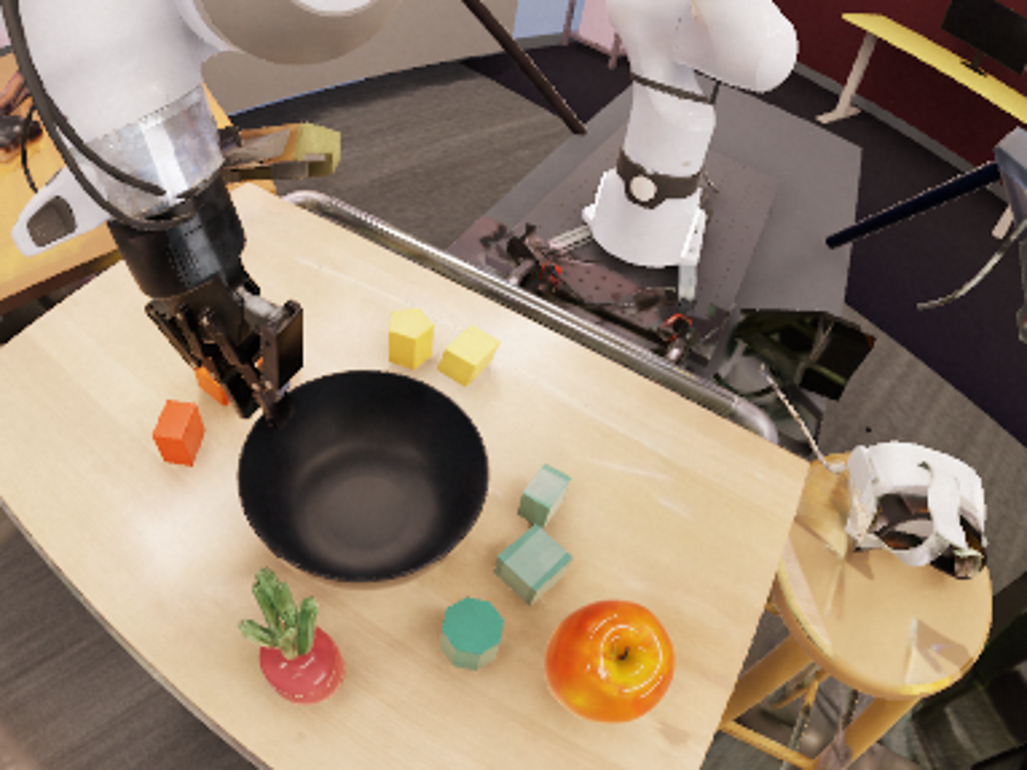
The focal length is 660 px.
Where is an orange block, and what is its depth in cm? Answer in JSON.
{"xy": [180, 422], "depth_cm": 44.9}
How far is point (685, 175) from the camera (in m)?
0.829
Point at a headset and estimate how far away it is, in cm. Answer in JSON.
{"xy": [910, 484], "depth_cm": 57.6}
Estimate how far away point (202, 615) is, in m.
0.387
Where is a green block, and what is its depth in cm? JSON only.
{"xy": [542, 486], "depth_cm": 47.5}
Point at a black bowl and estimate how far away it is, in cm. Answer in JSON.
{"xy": [309, 489], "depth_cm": 46.8}
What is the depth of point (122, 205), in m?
0.282
